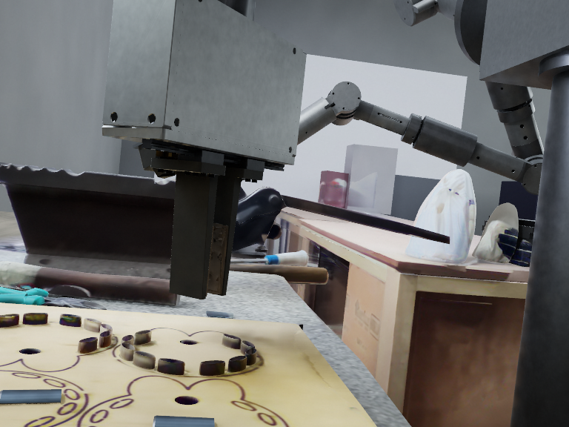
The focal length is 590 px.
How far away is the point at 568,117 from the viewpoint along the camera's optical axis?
549 millimetres

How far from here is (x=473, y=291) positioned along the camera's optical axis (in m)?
1.612

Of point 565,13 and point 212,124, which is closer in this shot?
point 212,124

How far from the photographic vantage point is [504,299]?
5.736 ft

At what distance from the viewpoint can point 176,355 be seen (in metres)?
0.328

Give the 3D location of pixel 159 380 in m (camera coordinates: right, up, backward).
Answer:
(-0.060, -0.080, -0.285)

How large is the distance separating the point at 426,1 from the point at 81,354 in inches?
30.95

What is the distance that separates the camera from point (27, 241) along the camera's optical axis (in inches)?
25.46

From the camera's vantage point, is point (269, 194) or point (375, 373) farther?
point (375, 373)

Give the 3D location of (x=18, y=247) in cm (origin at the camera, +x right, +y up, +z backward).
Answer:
(-43.9, -5.7, -97.7)

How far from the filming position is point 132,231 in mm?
669

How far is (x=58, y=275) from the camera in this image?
0.528 metres

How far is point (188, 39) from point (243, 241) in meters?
0.874

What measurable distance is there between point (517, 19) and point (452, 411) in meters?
1.393

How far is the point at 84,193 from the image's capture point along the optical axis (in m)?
0.644

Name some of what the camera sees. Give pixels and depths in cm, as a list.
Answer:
- cream navy striped bag (504,236): 182.1 cm

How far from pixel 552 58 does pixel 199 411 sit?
48.0 centimetres
